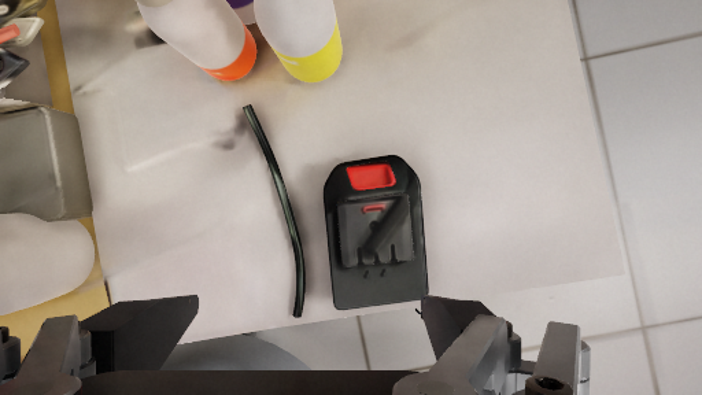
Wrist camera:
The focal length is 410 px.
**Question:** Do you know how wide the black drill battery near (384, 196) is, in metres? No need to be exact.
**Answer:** Around 0.07 metres, I'd say.

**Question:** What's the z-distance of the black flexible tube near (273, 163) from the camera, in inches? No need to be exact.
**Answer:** Roughly 13 inches.

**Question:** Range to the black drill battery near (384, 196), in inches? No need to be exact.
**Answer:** It's 12 inches away.

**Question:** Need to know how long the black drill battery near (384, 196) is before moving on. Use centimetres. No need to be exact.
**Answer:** Roughly 11 centimetres at its longest.

